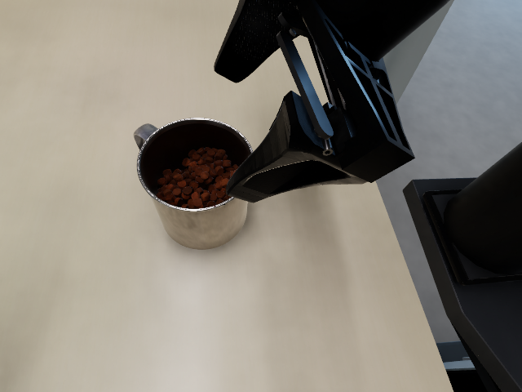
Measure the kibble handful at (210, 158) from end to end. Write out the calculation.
Physical size ≈ 3.4 cm
Opposite edges: (191, 174), (222, 149)
Size in the image = √((222 - 191)² + (174 - 149)²) = 40 px
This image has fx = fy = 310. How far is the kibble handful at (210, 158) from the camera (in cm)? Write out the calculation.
Distance = focal length × physical size / size in the image = 310 × 3.4 / 40 = 26.4 cm
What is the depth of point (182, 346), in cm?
23.2
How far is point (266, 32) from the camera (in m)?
0.205
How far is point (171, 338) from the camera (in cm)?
23.4
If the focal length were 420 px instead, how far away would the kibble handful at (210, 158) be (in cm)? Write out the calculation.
Distance = focal length × physical size / size in the image = 420 × 3.4 / 40 = 35.7 cm
